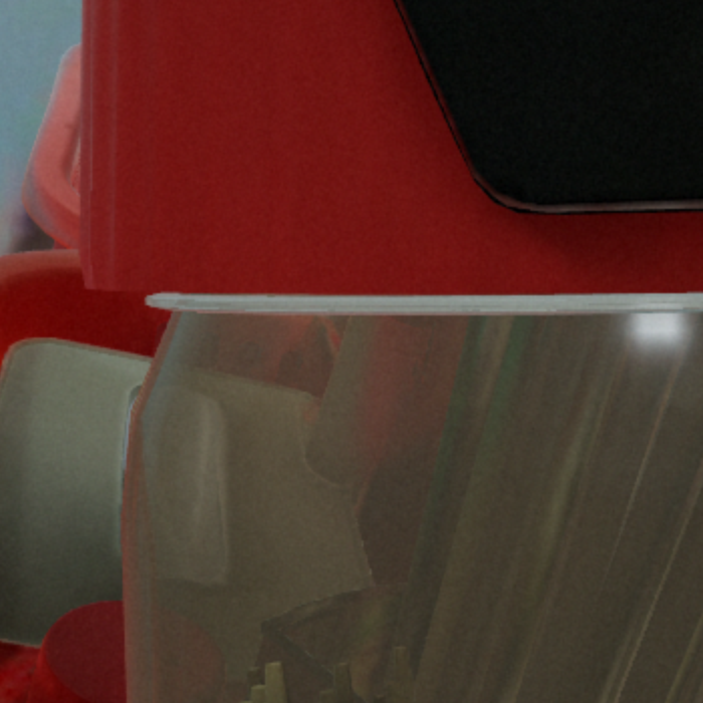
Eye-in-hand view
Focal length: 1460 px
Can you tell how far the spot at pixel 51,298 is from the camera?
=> 0.544 m
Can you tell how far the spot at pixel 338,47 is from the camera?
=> 0.051 m
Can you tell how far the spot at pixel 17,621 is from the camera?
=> 0.359 m
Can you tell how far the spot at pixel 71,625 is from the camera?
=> 0.332 m
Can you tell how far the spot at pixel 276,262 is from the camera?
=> 0.052 m
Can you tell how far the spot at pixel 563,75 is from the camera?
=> 0.044 m
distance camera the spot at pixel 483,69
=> 0.044 m
